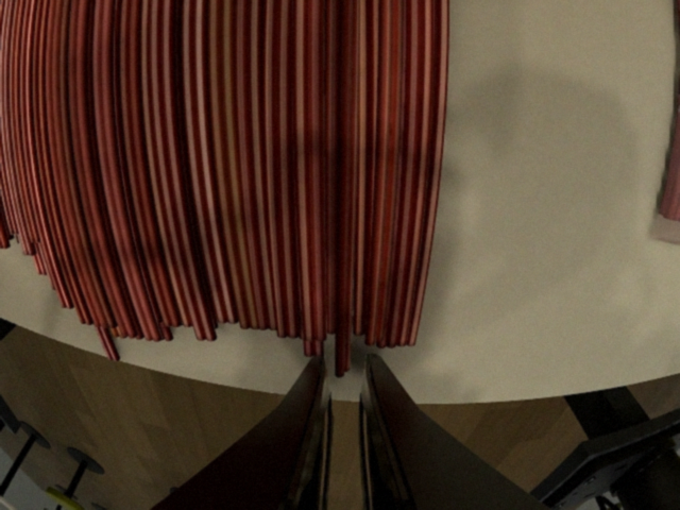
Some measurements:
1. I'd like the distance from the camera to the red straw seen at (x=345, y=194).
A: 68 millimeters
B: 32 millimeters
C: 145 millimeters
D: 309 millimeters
A
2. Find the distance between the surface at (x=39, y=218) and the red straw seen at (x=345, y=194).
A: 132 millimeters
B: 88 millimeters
B
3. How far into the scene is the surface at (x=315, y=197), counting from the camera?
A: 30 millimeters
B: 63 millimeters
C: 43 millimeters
B
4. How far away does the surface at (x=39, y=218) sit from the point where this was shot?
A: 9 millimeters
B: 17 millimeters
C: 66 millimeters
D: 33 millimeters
C
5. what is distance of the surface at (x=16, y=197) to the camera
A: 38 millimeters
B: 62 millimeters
B
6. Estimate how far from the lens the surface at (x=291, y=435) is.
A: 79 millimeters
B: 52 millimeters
B
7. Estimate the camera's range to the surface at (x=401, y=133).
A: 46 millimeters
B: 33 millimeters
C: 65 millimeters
C
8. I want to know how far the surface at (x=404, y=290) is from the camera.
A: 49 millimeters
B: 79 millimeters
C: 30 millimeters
B
